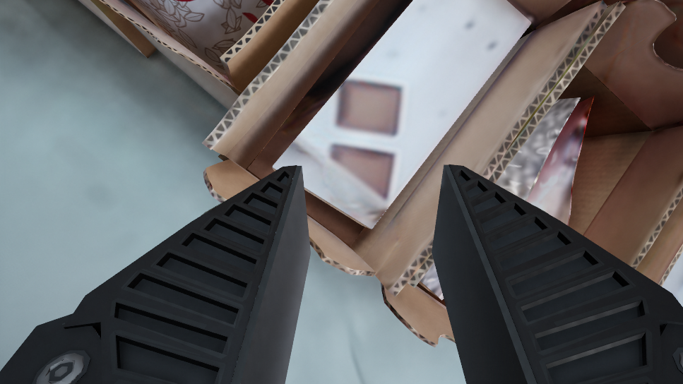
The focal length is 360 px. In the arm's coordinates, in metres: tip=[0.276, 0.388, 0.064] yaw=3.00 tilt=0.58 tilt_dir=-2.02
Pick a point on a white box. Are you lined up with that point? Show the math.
White box: pixel (402, 131)
Going straight down, the gripper lands at: (323, 190)
Error right in the picture: about 0.050 m
Error up in the picture: about 0.036 m
Picture right, in the arm's axes = (cos(yaw), sin(yaw)) = (cos(3.00), sin(3.00)) = (-0.990, 0.141)
Picture up, in the arm's axes = (-sin(yaw), cos(yaw)) = (-0.141, -0.990)
Move = error right * picture right + error up * picture up = 0.050 * (-0.990, 0.141) + 0.036 * (-0.141, -0.990) = (-0.055, -0.029) m
Goal = tip + move = (0.276, 0.388) + (-0.055, -0.029) = (0.221, 0.359) m
Distance to move = sqrt((-0.055)^2 + (-0.029)^2) = 0.062 m
Lined up (within 0.02 m)? 0.062 >= 0.02, so no
